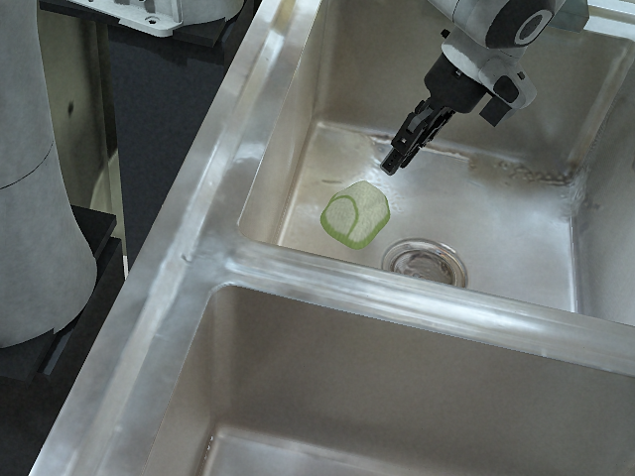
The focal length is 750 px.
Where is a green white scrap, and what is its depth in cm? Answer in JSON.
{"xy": [360, 202], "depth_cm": 101.8}
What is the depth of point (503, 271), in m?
1.000
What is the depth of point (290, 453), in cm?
77.1
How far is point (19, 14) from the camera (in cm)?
38.5
